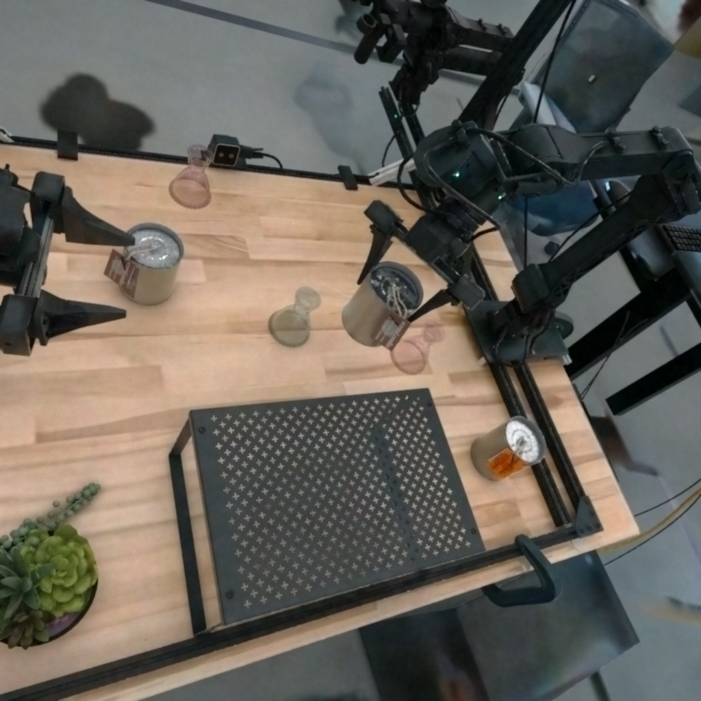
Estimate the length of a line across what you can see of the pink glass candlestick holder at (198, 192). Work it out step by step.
Real size ≈ 10.1 cm
Opposite edges: (189, 207), (192, 144)
Apparent size = √((192 − 189)² + (207 − 144)²) = 63 px
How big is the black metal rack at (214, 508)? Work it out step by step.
Real size ≈ 35.1 cm
Opposite edges: (178, 527), (450, 447)
Apparent size = √((450 − 178)² + (527 − 447)²) = 284 px
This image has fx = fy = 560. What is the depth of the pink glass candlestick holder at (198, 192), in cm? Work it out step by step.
Depth = focal length × real size / apparent size = 560 × 10.1 / 63 = 89.8 cm
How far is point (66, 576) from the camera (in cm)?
54.7
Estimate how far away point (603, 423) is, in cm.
233.9
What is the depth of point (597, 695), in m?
1.72
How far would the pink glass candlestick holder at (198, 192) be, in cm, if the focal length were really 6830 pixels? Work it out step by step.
Depth = focal length × real size / apparent size = 6830 × 10.1 / 63 = 1095.0 cm
